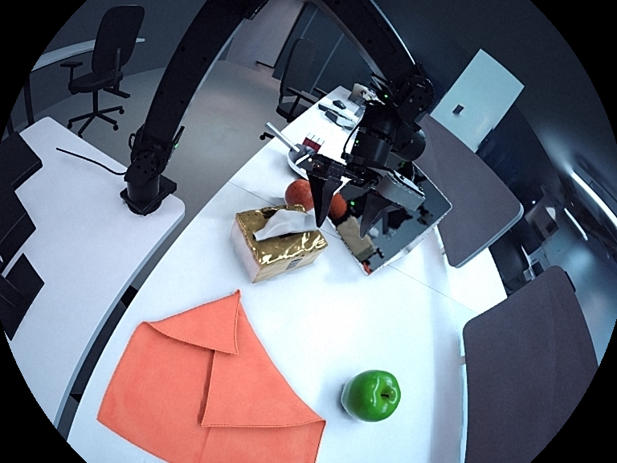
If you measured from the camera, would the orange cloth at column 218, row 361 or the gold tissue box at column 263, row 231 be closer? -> orange cloth
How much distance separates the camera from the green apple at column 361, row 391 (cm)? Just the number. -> 22.5
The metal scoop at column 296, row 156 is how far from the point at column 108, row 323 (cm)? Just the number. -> 72.9
